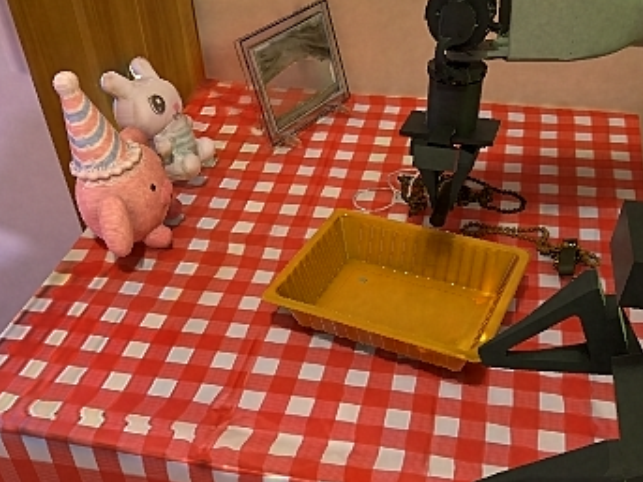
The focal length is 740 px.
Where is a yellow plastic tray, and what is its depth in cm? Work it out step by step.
Position in the image: (437, 308)
Endpoints: (298, 252), (504, 314)
Apparent size = sqrt((504 - 298)^2 + (314 - 252)^2) = 215 px
True size: about 25.8 cm
Depth = focal length * true size / apparent size = 740 * 25.8 / 215 = 88.8 cm
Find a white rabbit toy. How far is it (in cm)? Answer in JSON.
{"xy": [137, 102], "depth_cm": 102.4}
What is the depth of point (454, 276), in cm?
91.7
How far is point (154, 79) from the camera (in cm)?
105.8
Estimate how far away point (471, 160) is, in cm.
79.3
